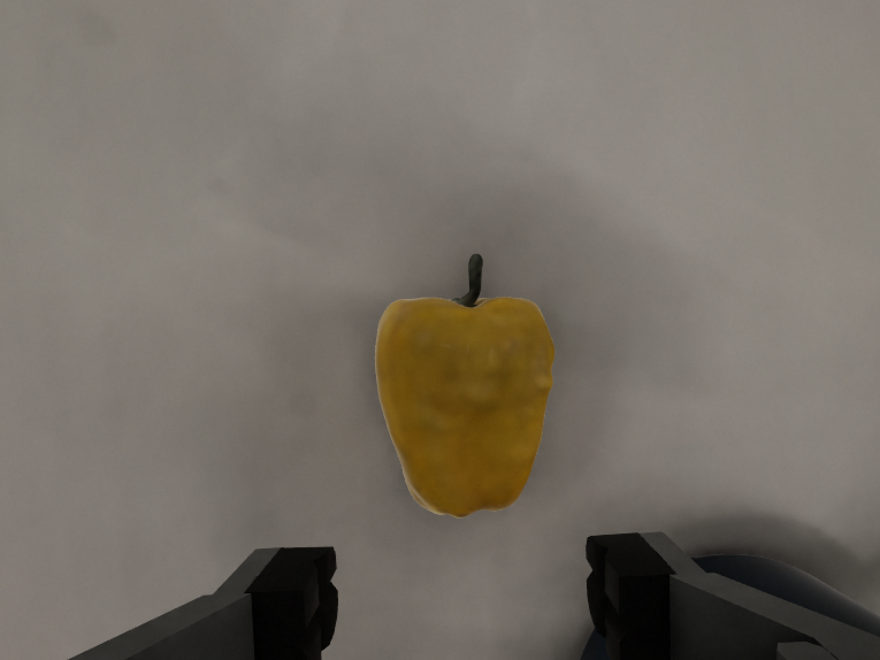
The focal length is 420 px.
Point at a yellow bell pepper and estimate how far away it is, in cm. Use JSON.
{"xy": [482, 406], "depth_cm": 14.7}
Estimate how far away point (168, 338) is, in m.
0.209
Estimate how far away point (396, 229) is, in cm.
20.8
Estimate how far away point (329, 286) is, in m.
0.209
